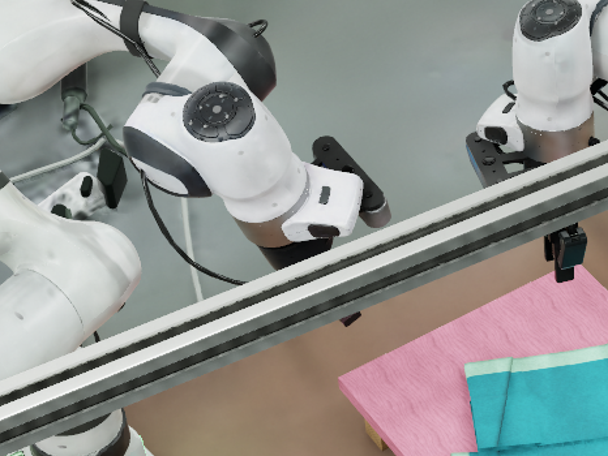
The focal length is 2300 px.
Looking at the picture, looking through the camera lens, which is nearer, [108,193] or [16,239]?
[16,239]

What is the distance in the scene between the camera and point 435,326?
304.2 cm

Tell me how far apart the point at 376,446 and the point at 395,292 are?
152.3 cm

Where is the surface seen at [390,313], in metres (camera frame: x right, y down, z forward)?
(0.116, 0.114, 3.069)

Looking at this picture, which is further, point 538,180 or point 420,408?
point 420,408

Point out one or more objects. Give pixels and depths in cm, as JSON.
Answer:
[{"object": "teal cloth", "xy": [525, 444], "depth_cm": 272.8}]

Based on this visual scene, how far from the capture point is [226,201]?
89.86 inches

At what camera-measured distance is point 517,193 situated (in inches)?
55.92

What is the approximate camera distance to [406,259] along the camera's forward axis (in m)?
1.382

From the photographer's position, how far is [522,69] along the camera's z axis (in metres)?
2.497

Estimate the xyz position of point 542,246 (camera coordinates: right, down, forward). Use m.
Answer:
(0.325, 0.026, 3.129)

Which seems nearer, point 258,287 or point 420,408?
point 258,287

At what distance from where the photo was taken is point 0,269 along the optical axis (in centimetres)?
427.6

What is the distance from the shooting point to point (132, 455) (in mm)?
2798

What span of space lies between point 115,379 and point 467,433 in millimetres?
1474

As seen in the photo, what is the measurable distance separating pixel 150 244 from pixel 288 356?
50.69 inches

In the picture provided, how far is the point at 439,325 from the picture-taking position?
304.3 centimetres

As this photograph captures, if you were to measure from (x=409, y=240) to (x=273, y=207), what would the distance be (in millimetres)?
868
